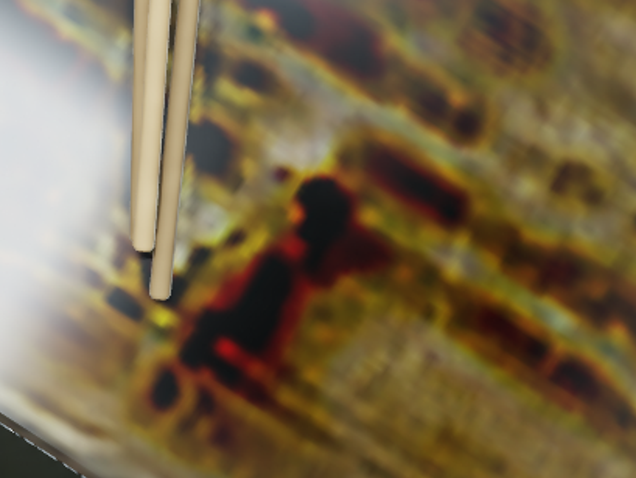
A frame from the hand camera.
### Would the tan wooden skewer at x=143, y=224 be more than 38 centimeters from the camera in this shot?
no

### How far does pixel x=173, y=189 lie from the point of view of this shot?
19.4 centimeters

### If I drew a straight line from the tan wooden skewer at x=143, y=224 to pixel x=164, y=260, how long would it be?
0.5 centimeters

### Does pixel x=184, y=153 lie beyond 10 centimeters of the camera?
yes

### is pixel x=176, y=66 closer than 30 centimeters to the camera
yes

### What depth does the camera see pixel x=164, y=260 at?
19.5 centimeters

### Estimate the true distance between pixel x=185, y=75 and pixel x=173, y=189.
1.2 centimeters

